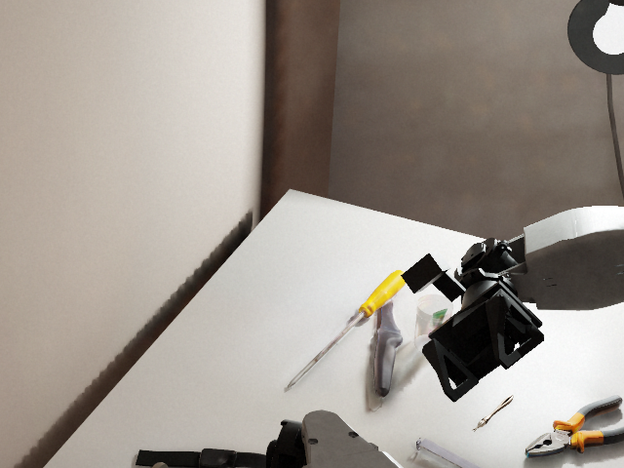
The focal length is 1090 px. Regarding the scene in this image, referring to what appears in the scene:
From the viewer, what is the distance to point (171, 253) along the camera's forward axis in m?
1.47

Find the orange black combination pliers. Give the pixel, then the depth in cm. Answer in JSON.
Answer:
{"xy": [565, 432], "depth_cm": 123.9}

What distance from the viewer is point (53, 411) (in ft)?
4.17

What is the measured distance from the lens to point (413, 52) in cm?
184.0

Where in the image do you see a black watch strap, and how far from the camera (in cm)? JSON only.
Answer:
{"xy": [210, 460], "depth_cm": 117.1}

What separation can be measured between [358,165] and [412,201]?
0.12 meters

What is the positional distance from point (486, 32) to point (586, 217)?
0.63 m

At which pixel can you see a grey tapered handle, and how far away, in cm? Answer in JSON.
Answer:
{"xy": [381, 370], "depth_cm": 130.6}

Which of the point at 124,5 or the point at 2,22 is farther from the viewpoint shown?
the point at 124,5

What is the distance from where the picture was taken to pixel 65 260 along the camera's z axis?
3.966 ft

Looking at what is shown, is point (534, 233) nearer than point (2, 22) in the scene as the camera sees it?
No

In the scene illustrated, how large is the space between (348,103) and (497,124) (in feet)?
0.88

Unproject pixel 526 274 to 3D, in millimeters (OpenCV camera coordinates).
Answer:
(236, 44, 1210)

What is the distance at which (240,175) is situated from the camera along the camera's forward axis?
1.62 meters

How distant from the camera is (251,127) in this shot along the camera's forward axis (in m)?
1.62

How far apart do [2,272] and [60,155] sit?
0.457 feet

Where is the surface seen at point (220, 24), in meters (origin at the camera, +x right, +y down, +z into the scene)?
(-0.120, -0.276, 1.429)

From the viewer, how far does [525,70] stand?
1780 millimetres

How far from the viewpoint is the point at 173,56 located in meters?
1.32

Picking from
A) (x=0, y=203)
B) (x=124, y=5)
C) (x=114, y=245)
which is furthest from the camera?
(x=114, y=245)
